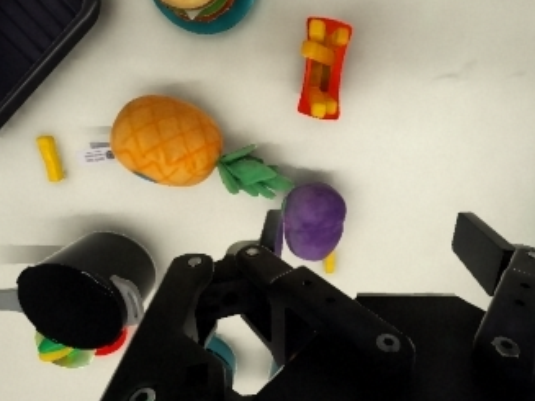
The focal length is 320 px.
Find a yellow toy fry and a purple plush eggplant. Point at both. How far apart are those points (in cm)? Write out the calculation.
Yellow toy fry: pixel (49, 143), depth ≈ 34.5 cm
Purple plush eggplant: pixel (314, 236), depth ≈ 32.2 cm
Gap in the image plane ≈ 30.3 cm
Depth gap = 34.5 − 32.2 = 2.3 cm
Distance = √(gap in the image plane² + depth gap²) = √(30.3² + 2.3²) = 30.4 cm
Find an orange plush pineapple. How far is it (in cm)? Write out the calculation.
Pixel: (180, 130)
Opposite edges: (181, 186), (198, 108)
Apparent span = √((198 − 181)² + (186 − 108)²) = 80 px
Physical span ≈ 7.5 cm
Distance from the camera = focal length × physical span ÷ apparent span = 320 × 7.5 ÷ 80 = 30.0 cm
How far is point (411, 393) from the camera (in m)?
0.065
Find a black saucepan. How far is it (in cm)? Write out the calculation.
Pixel: (62, 290)
Opposite edges: (48, 257), (94, 350)
Apparent span = √((94 − 48)² + (350 − 257)²) = 104 px
Physical span ≈ 11.6 cm
Distance from the camera = focal length × physical span ÷ apparent span = 320 × 11.6 ÷ 104 = 35.7 cm
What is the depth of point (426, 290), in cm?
42.3
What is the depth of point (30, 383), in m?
0.500
